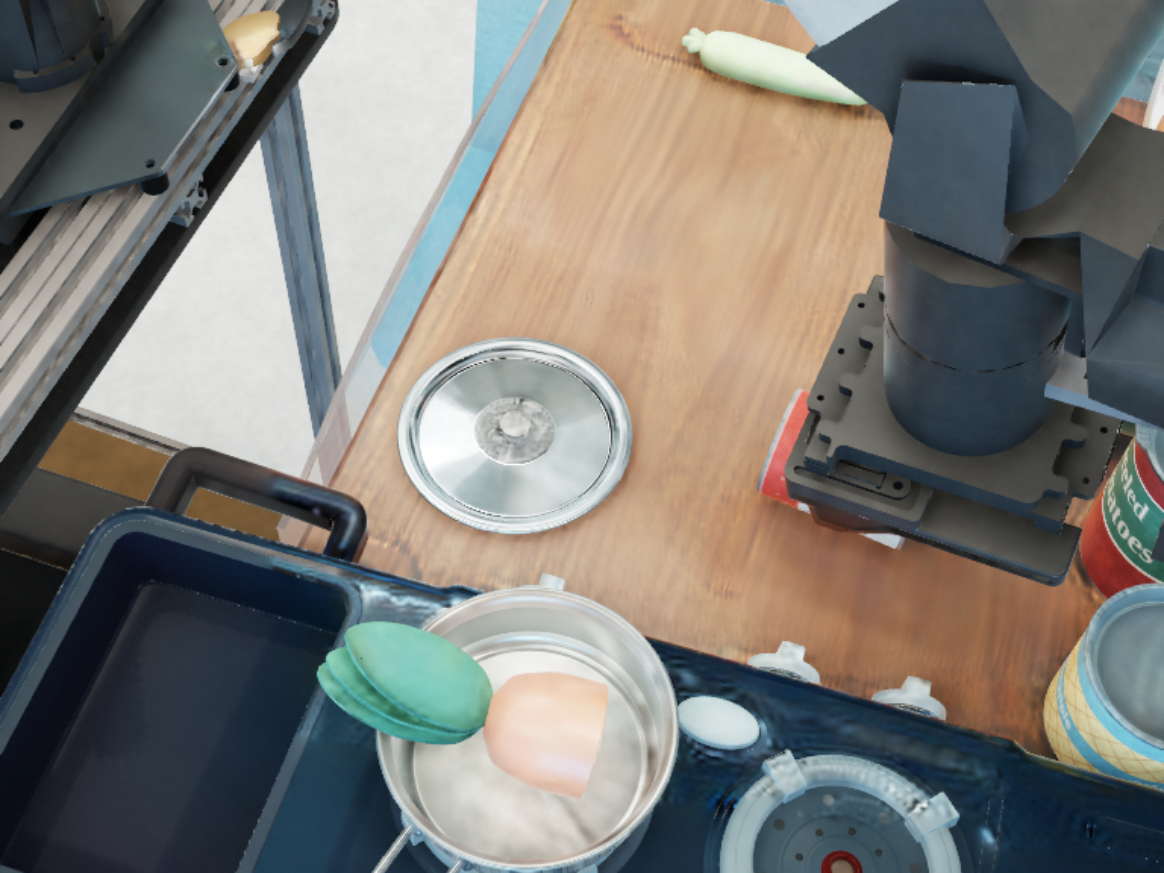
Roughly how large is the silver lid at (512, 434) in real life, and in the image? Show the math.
Actual size ≈ 9.9 cm
Endpoints: (397, 434), (632, 434)
Size in the image = 632 - 397 = 235 px
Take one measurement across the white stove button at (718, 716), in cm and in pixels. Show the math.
Actual size ≈ 1.8 cm
Endpoints: (718, 699), (718, 748)
Size in the image = 748 - 699 = 49 px
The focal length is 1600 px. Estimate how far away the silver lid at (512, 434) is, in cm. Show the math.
Distance = focal length × actual size / size in the image = 1600 × 9.9 / 235 = 67.4 cm
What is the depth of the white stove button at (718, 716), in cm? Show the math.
Distance = focal length × actual size / size in the image = 1600 × 1.8 / 49 = 58.8 cm
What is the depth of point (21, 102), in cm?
69.2
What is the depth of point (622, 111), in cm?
78.4
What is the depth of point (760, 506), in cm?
66.2
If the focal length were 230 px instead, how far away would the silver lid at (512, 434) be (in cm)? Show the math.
Distance = focal length × actual size / size in the image = 230 × 9.9 / 235 = 9.7 cm
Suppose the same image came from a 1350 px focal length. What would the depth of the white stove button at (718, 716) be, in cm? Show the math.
Distance = focal length × actual size / size in the image = 1350 × 1.8 / 49 = 49.6 cm
